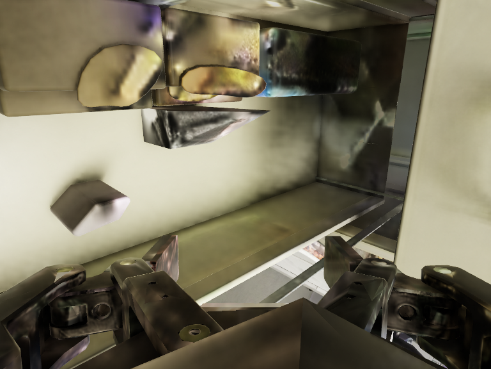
[request] In the photo, does the point at <446, 213> appear to the left of the hand? Yes or no?
[reply] No
[request] Left or right of the claw is the small box at <90, 201>?
[reply] Left
[request] how much to move the arm left or right and up or down so it lines up with the point at <247, 145>
[reply] Left: 0.0 inches; up: 2.1 inches
[request] Report the horizontal and vertical correction that brings the gripper in line with the dark wedge at <198, 122>.
[reply] Left: 2.2 inches; up: 3.1 inches
[request] In the direction the gripper is pointing, how far off is the point at <250, 51>?
[reply] 8.9 inches
[request] Up or down from the gripper's aim in the wrist cam: how far to the point at <250, 51>?
[reply] Up: 6.3 inches
[request] Looking down the gripper's axis, how far ahead of the tips is the small box at <90, 201>?
[reply] 6.5 inches
